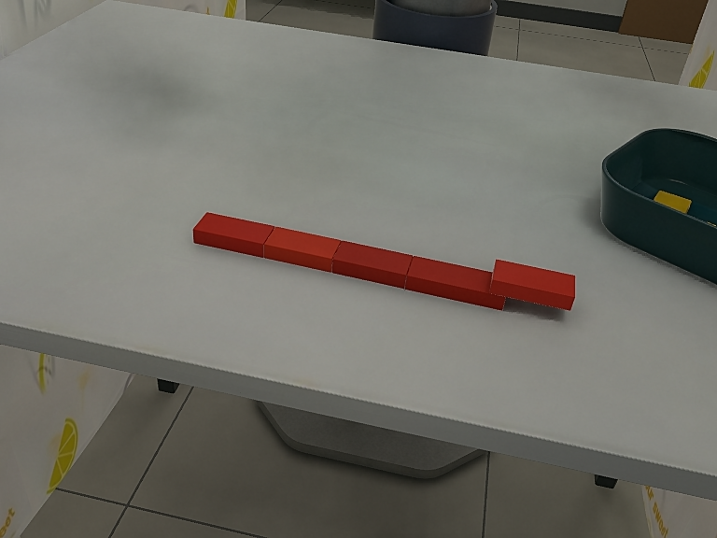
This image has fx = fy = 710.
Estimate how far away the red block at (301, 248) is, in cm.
55.6
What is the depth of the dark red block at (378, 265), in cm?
54.0
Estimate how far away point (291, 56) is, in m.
0.91
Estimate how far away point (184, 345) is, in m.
0.47
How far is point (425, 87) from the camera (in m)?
0.86
